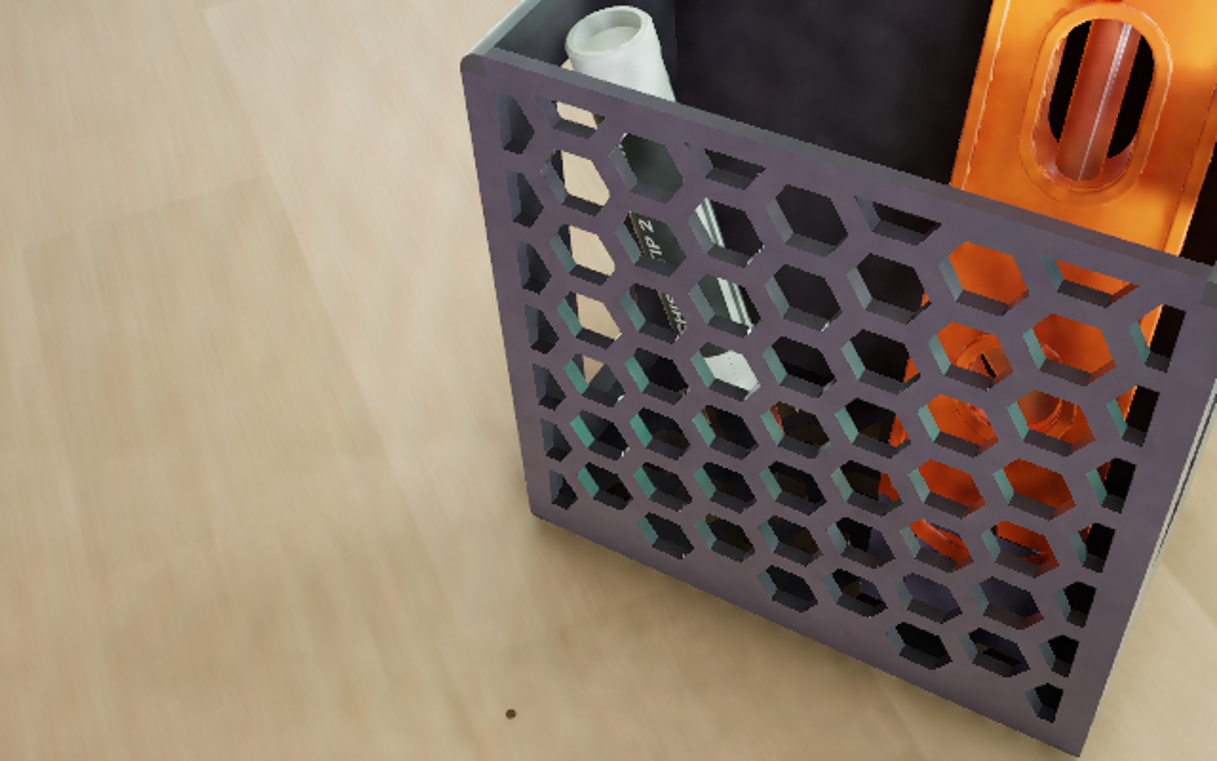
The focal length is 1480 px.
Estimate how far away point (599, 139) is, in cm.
25.7
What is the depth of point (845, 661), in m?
0.328
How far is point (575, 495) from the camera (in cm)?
35.4
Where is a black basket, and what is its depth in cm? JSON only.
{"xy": [788, 101], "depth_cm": 32.1}
